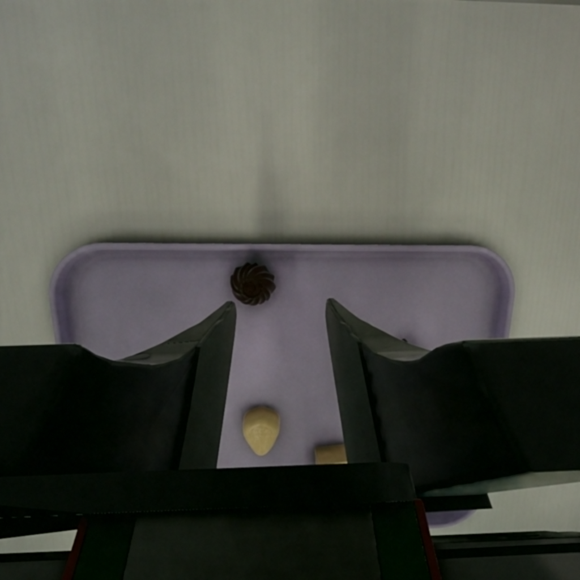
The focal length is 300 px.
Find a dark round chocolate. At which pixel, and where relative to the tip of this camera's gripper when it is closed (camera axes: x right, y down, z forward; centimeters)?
(250, 284), offset (-1.9, -0.7, 4.0)

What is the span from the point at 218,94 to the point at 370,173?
0.108 metres

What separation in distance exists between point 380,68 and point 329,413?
239 mm

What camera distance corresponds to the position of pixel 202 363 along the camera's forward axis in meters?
0.087

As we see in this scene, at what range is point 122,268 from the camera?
0.197 meters

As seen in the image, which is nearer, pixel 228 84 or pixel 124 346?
pixel 228 84

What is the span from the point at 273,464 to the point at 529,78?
0.324 meters

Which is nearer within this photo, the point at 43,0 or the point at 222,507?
the point at 222,507

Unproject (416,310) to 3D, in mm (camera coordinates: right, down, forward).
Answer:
(91, 15, 215)

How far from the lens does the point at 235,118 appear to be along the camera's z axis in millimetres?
188

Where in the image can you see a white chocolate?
(256, 430)

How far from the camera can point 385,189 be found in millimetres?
201

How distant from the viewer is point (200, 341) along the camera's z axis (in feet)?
0.292

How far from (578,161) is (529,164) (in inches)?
1.38

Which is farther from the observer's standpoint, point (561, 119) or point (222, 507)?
point (561, 119)

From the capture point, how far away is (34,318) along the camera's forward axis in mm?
202

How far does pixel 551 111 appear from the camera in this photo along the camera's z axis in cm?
19.9

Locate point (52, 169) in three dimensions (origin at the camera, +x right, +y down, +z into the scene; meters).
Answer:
(-0.149, -0.076, 0.186)

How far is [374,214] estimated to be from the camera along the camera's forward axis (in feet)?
0.669
